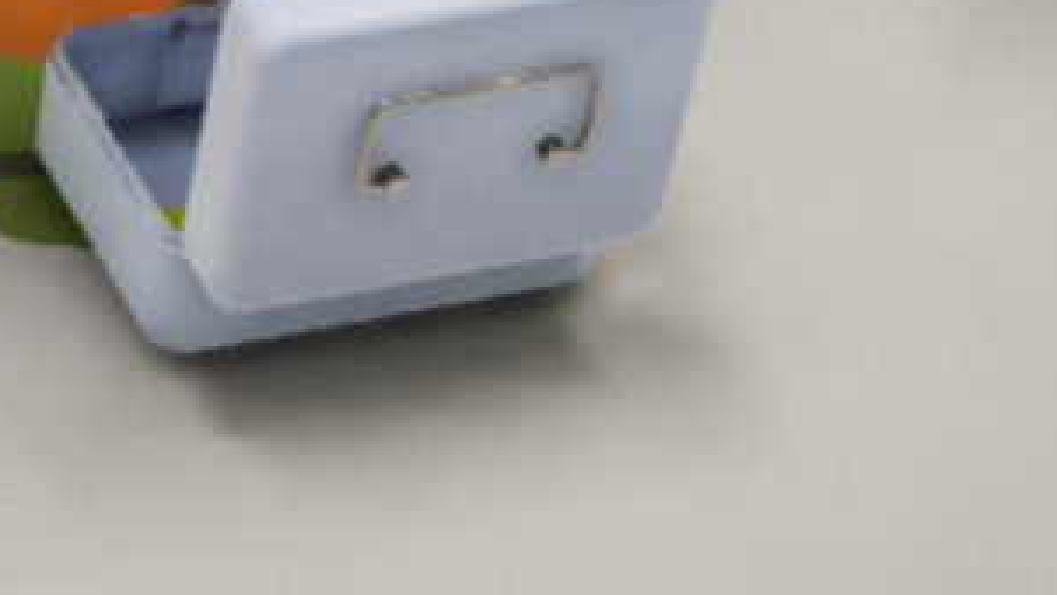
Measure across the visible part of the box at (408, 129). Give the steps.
Physical span: about 17.0 cm
Edges: (63, 192), (695, 77)
Span in the image = sqrt((695 - 63)^2 + (192 - 77)^2) = 642 px
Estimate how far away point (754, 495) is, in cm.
148.1
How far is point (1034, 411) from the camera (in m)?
1.520
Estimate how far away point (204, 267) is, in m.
1.449
